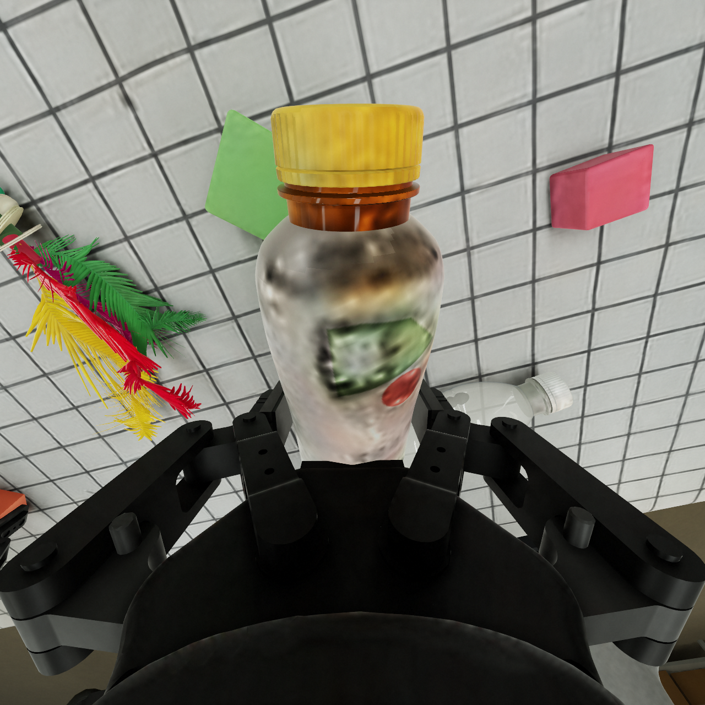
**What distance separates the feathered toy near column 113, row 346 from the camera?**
About 20.7 centimeters.

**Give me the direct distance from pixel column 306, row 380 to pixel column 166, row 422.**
About 26.3 centimeters.

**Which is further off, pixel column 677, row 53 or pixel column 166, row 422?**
Pixel column 166, row 422.

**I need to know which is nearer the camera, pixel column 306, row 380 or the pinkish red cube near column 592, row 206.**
Pixel column 306, row 380.

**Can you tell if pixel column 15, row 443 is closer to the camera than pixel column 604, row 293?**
No.

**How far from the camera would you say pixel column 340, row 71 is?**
About 16.7 centimeters.

